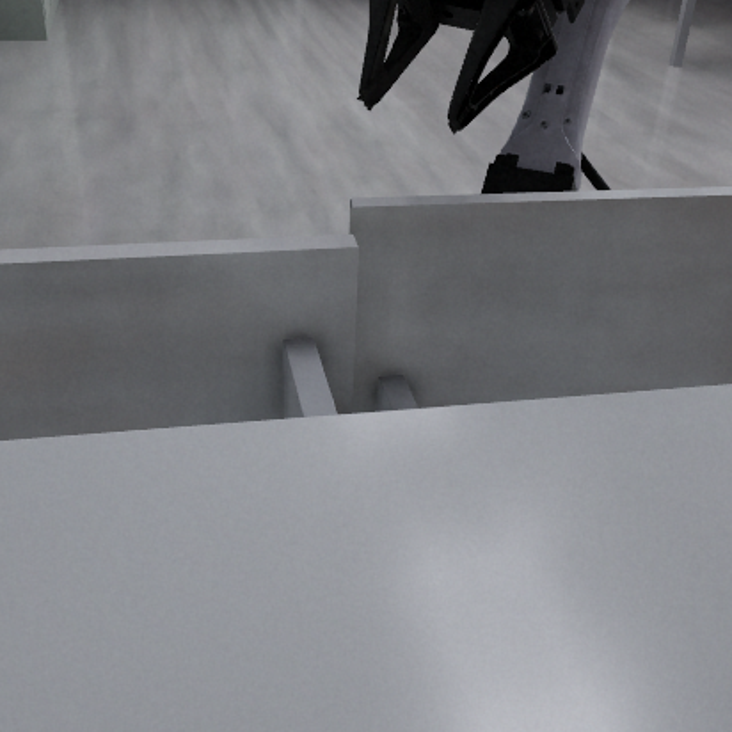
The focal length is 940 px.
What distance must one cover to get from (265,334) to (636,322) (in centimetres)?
24.0

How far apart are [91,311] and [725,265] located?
363mm

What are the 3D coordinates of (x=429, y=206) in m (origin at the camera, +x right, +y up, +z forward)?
(0.033, 0.084, 0.498)

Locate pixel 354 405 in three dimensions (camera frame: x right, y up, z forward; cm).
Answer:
(-0.7, -2.4, 55.3)

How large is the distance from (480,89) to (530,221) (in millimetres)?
74

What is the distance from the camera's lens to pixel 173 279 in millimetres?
425

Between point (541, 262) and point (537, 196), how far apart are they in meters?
0.037

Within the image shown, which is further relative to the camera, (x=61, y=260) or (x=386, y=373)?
(x=386, y=373)

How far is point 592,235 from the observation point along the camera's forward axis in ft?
1.730

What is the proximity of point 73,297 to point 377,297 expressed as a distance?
17.0cm

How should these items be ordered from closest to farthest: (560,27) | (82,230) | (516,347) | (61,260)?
1. (61,260)
2. (516,347)
3. (560,27)
4. (82,230)

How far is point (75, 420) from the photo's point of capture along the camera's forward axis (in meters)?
0.452

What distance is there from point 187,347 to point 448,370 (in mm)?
173

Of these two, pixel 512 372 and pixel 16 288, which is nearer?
pixel 16 288

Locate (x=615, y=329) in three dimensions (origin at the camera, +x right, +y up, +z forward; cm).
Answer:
(15.0, 2.2, 56.4)

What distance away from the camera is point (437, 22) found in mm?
548

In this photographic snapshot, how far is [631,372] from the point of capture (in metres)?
0.583

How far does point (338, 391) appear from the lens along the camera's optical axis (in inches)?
18.72

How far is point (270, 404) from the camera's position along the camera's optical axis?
1.545 ft

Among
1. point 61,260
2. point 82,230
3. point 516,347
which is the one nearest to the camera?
point 61,260

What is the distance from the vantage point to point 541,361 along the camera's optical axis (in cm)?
56.5

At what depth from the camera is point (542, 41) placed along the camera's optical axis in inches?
19.68

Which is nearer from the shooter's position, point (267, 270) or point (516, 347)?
point (267, 270)
